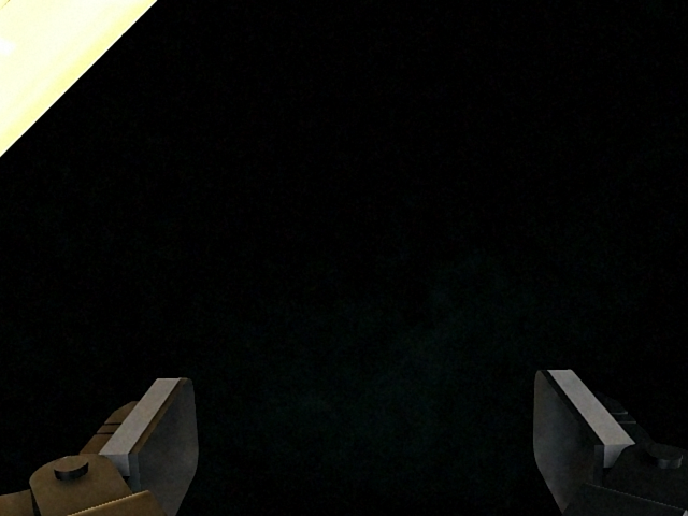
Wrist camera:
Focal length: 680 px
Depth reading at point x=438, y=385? About 25 centimeters.
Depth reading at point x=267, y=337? About 24 centimeters.
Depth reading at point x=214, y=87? About 20 centimeters.
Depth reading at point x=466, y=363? About 24 centimeters.
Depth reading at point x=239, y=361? About 24 centimeters.
